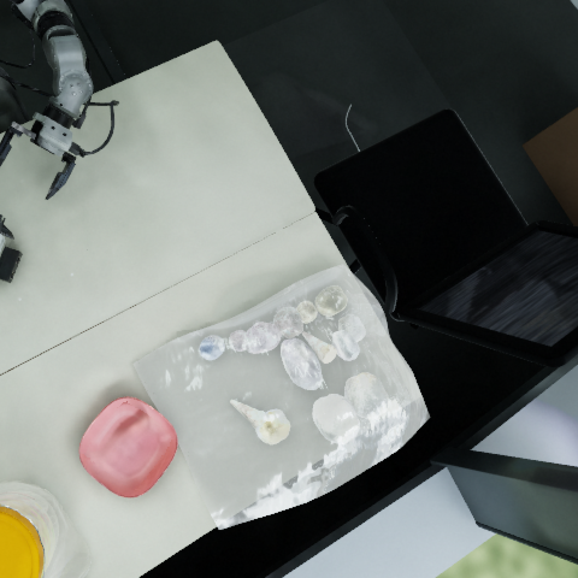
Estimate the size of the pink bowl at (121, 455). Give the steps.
Physical span: about 14.2 cm
Edge pixels: (100, 484), (155, 410)
Span in the image = sqrt((155 - 100)^2 + (484 - 410)^2) = 92 px
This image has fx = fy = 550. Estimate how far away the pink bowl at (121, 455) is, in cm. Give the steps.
Depth = focal length * physical span / span in the image = 550 * 14.2 / 92 = 84.9 cm
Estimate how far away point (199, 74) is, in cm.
107.3
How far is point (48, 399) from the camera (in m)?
0.926
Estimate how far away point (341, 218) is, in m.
1.361
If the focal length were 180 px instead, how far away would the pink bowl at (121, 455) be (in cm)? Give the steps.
Depth = focal length * physical span / span in the image = 180 * 14.2 / 92 = 27.8 cm
